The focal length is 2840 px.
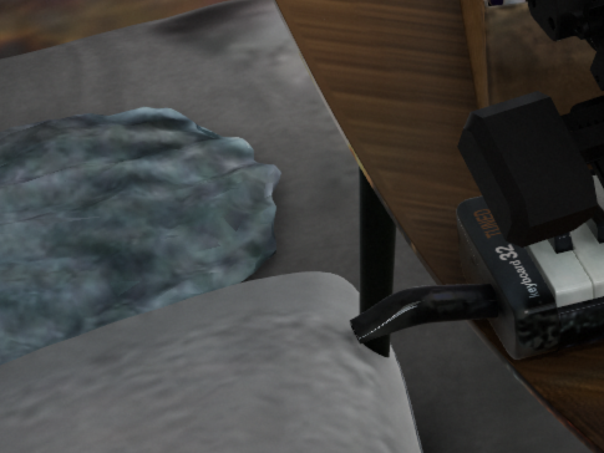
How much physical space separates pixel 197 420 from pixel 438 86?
403mm

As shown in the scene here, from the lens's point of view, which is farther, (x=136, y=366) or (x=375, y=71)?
(x=136, y=366)

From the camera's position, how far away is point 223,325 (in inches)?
79.43

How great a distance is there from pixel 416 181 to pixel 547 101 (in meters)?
0.258

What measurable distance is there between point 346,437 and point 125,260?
465 millimetres

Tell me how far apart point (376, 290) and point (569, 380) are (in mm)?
615

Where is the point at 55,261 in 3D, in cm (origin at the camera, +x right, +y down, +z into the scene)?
(-20.0, 2.9, 230.3)

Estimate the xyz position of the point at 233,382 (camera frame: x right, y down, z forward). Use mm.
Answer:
(-47, 106, 1932)

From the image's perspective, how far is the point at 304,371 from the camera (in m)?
1.942

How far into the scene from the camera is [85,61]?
267.1 cm

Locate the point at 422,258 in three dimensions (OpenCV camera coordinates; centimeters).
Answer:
(6.1, 1.6, 144.2)

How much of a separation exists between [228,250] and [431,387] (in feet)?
0.804

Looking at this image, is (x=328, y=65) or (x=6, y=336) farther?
(x=6, y=336)

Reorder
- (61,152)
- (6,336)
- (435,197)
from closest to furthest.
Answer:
(435,197) < (6,336) < (61,152)

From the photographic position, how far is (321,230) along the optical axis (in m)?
2.356

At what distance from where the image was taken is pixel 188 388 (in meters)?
1.932

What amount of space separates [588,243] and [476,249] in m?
0.055

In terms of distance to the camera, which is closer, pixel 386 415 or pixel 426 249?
pixel 426 249

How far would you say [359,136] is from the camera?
5.063ft

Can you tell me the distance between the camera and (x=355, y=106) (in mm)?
1570

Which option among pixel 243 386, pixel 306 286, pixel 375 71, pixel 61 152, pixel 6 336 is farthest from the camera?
pixel 61 152

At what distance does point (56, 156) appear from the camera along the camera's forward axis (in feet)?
7.972

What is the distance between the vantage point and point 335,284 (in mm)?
2116
